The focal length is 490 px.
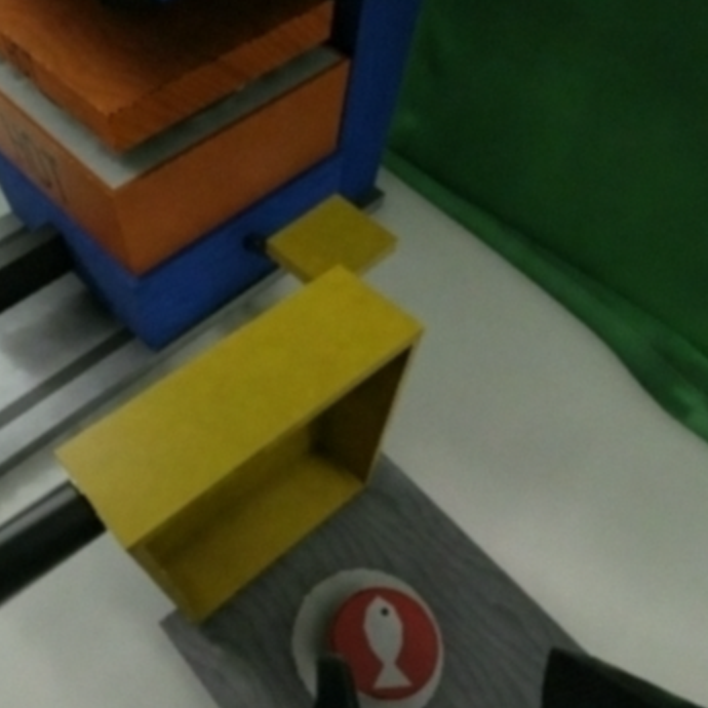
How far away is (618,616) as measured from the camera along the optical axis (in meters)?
0.234

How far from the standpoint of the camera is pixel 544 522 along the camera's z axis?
25.7cm

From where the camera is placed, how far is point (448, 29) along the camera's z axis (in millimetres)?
365

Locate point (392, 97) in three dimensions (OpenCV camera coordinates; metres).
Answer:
(0.009, -0.127, 0.330)

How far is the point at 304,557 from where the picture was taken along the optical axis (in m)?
0.179

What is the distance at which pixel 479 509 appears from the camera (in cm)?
25.4

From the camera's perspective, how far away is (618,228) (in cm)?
34.8

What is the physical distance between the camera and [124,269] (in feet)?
0.753

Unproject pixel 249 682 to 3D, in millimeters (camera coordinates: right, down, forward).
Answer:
(-38, 120, 145)

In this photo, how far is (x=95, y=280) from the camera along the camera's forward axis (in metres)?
0.259

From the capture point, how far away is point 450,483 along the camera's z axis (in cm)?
26.0

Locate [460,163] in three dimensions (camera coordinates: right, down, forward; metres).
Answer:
(0.056, -0.107, 0.388)

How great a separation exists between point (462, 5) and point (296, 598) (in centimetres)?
33.8

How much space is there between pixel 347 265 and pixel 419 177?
18.9 centimetres
